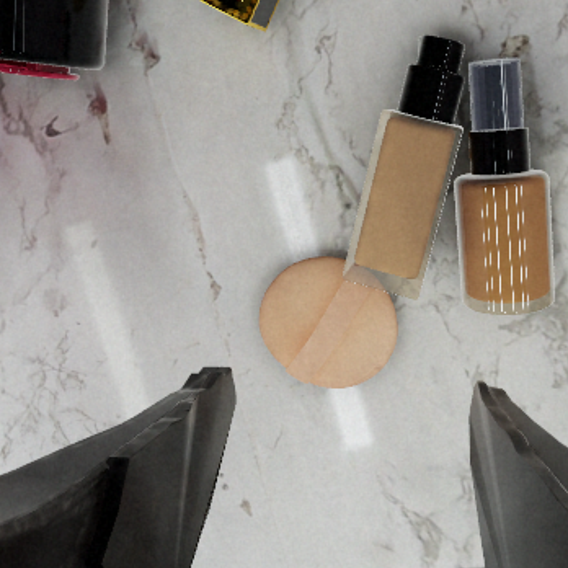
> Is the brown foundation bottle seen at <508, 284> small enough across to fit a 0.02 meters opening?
no
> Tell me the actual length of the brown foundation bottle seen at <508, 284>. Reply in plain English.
Roughly 0.069 meters.
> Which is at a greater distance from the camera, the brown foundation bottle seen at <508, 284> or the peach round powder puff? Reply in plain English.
That's the peach round powder puff.
